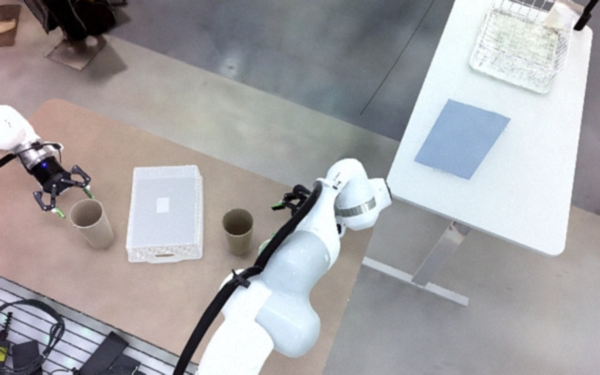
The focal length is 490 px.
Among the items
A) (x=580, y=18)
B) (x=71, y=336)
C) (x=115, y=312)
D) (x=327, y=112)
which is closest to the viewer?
(x=115, y=312)

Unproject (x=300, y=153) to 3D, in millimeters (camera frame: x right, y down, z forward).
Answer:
(3, -192, 2775)

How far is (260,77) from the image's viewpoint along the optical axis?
305.6 cm

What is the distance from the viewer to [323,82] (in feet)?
10.072

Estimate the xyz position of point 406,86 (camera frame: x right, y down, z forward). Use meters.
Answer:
(0.668, -0.633, 3.105)

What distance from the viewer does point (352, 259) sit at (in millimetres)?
1477

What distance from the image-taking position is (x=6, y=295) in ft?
4.906

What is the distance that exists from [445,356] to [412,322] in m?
0.207

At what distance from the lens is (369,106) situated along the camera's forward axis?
9.830 ft

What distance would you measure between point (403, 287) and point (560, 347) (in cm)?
76.0

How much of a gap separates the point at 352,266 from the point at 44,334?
92.0 cm

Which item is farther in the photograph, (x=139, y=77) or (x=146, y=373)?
(x=139, y=77)

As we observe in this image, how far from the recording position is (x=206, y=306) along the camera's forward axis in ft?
4.497

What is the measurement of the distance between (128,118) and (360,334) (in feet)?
5.681

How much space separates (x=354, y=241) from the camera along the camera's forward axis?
1509mm

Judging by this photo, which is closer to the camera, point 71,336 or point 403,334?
point 71,336

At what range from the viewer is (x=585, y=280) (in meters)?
2.490
